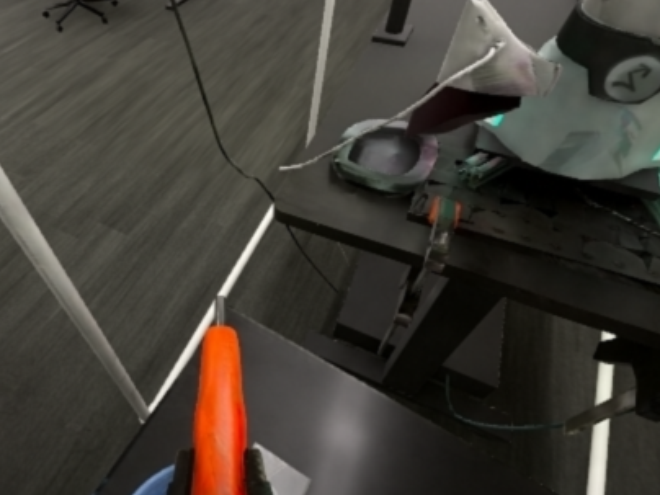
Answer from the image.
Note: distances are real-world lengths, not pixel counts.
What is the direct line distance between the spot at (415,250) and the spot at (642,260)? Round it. approx 21 centimeters
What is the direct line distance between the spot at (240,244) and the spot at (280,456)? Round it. approx 136 centimeters
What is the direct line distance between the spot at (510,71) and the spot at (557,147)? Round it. approx 14 centimeters
